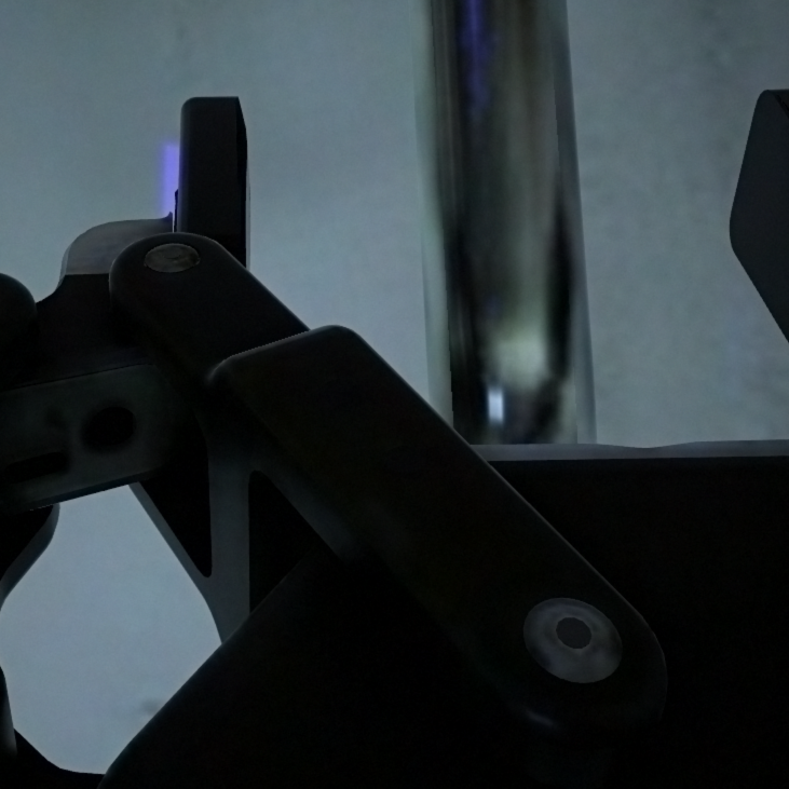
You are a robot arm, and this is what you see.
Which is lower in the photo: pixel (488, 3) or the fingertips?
The fingertips.

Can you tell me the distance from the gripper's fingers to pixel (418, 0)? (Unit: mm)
21 millimetres.

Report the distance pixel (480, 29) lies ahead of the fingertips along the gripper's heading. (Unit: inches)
0.2 inches.

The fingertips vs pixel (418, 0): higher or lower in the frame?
Lower.

